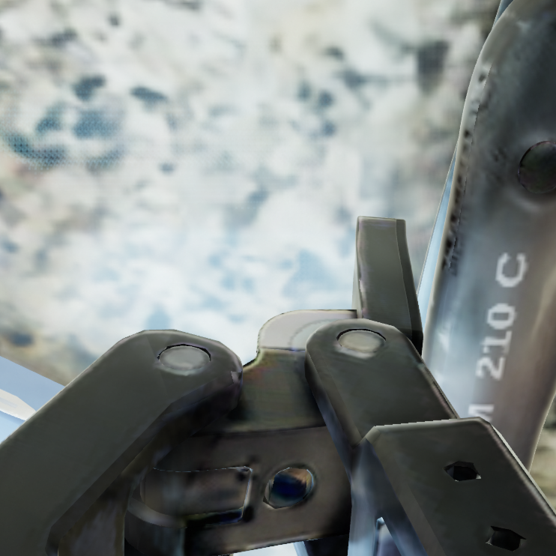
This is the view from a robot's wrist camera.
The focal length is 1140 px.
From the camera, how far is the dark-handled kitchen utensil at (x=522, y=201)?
152 millimeters.

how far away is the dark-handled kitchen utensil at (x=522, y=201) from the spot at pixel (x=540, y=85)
16 millimeters.

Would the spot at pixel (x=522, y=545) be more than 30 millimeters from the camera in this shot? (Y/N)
Y.

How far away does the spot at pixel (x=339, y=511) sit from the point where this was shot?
123 millimeters.

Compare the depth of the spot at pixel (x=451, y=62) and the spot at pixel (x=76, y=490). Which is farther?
The spot at pixel (x=451, y=62).

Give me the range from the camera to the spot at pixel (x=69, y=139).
171 millimeters.

